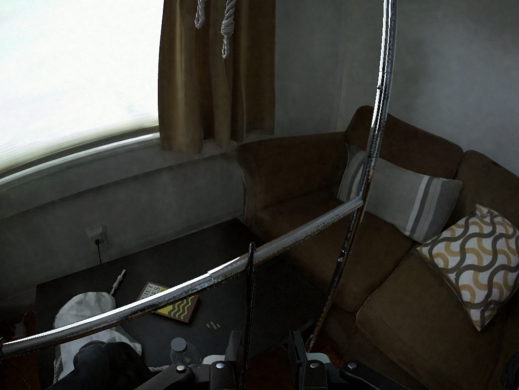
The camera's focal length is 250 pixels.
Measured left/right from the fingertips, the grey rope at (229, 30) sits 40 mm to the left.
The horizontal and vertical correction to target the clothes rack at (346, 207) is 142 mm to the right and 86 mm up.
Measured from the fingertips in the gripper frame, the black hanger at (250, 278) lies 14 mm to the left, 4 mm up and 135 mm forward.
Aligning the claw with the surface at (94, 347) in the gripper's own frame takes 275 mm to the left and 146 mm down.
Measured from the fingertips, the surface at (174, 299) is 129 mm away.
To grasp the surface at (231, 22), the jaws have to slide left.
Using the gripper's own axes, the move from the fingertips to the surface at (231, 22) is 38 mm to the left, 310 mm up and 92 mm forward.
